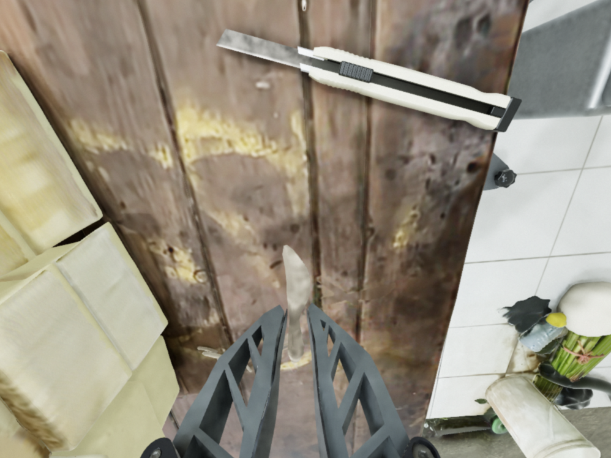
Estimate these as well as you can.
(1) In this picture, how far from the camera is the block near [42, 311]?
(A) 263 mm
(B) 530 mm
(C) 65 mm
(D) 131 mm
Solution: D
(2) how far away is the off-white cylinder near [548, 437] from the camera in this shot
(A) 1152 mm
(B) 2495 mm
(C) 1696 mm
(D) 3672 mm
Solution: A
(3) In the actual world, the block near [42, 311] is how far from the off-white cylinder near [548, 437]?
(A) 3552 mm
(B) 1941 mm
(C) 6501 mm
Solution: B
(4) What distance is there between the spot at [54, 220] and the cream utility knife near [418, 89]?
(A) 243 mm
(B) 130 mm
(C) 70 mm
(D) 38 mm
Solution: A
(5) how far away is the spot at [538, 305] from the camera in this shot
(A) 412 mm
(B) 585 mm
(C) 831 mm
(D) 1180 mm
Solution: D
(6) What distance separates the cream utility knife near [418, 89] from the camera?
(A) 48 mm
(B) 145 mm
(C) 253 mm
(D) 83 mm
Solution: B
(7) What distance separates the spot at [541, 38] from the camera?
(A) 162 mm
(B) 310 mm
Solution: B
